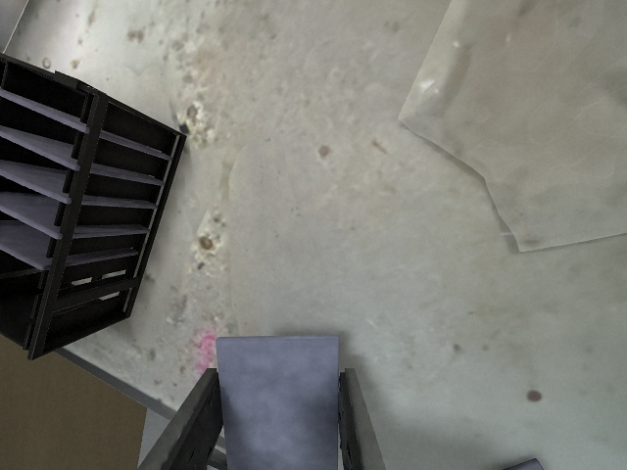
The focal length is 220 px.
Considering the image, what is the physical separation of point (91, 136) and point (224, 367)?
111 millimetres

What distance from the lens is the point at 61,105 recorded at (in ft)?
0.401

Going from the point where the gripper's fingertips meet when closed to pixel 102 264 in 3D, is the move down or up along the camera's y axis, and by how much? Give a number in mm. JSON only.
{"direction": "up", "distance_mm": 49}

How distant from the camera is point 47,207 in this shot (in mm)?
119

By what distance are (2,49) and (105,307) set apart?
192 mm

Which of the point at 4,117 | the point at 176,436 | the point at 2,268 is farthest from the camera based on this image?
the point at 2,268

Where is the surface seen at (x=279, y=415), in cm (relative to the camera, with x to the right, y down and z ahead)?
(-1.4, 7.3, 9.0)

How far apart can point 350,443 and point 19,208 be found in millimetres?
172

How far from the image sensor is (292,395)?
89 mm

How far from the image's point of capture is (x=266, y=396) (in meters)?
0.089

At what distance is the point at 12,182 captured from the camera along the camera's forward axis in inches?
4.60

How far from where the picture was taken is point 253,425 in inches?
3.59

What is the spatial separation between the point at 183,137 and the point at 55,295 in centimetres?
10.3

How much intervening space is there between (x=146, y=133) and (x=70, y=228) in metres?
0.061

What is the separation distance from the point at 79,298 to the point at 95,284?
0.015 m

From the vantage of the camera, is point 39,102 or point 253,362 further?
point 39,102

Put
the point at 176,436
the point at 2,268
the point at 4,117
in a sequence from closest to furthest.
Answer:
the point at 176,436
the point at 4,117
the point at 2,268

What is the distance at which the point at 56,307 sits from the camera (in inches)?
4.30

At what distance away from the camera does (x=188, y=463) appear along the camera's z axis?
67 millimetres

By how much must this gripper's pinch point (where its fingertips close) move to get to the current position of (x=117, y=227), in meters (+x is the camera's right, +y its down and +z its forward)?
(-0.098, -0.070, 0.035)

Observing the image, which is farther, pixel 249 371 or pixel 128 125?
pixel 128 125

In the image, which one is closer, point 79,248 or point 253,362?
point 253,362

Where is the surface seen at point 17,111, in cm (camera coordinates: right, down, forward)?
(-14.4, -6.0, 10.9)

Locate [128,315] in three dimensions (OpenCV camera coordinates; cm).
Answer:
(-12.8, 5.6, 15.5)

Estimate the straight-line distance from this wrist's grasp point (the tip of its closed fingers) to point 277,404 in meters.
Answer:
0.003

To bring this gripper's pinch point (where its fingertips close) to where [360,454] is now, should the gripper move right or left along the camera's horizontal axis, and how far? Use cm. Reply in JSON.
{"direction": "right", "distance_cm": 2.6}

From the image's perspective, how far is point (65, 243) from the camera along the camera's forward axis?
0.334ft
